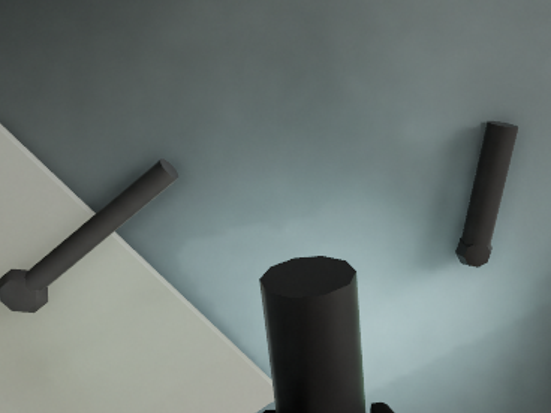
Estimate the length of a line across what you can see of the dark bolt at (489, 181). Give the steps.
Actual span ≈ 7.5 cm
Edges: (469, 266), (504, 122)
Span in pixels = √((504 − 469)² + (266 − 122)²) = 148 px
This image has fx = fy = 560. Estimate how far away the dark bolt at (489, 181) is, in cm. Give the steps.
Depth = focal length × actual span / span in pixels = 560 × 7.5 / 148 = 28.4 cm
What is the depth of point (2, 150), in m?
0.276
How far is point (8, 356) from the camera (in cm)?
31.7
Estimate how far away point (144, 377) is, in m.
0.325
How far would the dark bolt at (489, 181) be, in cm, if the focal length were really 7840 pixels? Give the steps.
Depth = focal length × actual span / span in pixels = 7840 × 7.5 / 148 = 397.3 cm
